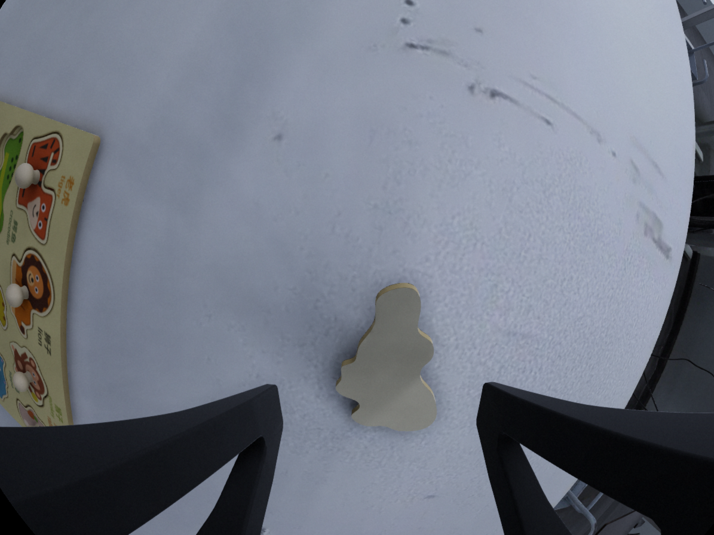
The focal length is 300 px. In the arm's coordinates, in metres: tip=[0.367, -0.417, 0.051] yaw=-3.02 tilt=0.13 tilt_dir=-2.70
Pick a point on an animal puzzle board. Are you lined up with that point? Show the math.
Animal puzzle board: pixel (82, 155)
Spot straight below the gripper: (368, 363)
Offset right in the picture ≈ -0.127 m
Offset up in the picture ≈ 0.081 m
Picture right, in the arm's axes = (cos(yaw), sin(yaw)) = (cos(-3.02), sin(-3.02)) = (-0.993, -0.121)
Picture up, in the arm's axes = (-sin(yaw), cos(yaw)) = (0.121, -0.993)
Move = offset right · picture right + offset up · picture up = -0.127 · (-0.993, -0.121) + 0.081 · (0.121, -0.993) = (0.136, -0.065) m
Goal = tip + move = (0.367, -0.417) + (0.136, -0.065) = (0.503, -0.482) m
Length of the move = √(0.136² + (-0.065)²) = 0.151 m
Lined up (within 0.02 m)? 0.151 ≥ 0.02, so no
